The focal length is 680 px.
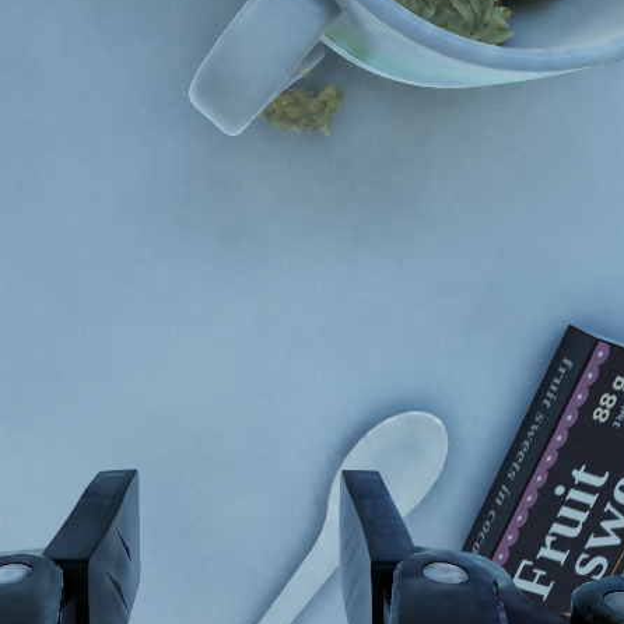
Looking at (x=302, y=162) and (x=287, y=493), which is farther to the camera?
(x=287, y=493)

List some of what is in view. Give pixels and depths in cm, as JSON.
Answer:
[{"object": "white spoon", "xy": [410, 459], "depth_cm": 25.3}]

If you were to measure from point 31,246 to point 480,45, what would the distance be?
0.506ft

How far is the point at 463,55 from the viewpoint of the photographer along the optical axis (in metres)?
0.139

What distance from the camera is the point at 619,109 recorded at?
0.240 metres

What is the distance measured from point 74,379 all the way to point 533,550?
17.5cm

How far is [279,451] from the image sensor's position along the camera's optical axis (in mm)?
250

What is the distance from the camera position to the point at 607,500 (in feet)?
0.824

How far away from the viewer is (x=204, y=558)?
0.840 feet

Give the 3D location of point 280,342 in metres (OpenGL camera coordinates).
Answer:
(-0.012, -0.011, -0.241)

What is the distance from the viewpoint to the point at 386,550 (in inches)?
3.61

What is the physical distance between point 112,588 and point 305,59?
0.491 feet

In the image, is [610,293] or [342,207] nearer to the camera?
[342,207]

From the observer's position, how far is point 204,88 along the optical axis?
15.6 centimetres

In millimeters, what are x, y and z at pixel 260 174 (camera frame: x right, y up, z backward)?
(-17, 46, -226)

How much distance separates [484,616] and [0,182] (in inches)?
7.88

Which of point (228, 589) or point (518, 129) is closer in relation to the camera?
point (518, 129)

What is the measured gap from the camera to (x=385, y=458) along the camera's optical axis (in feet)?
0.835
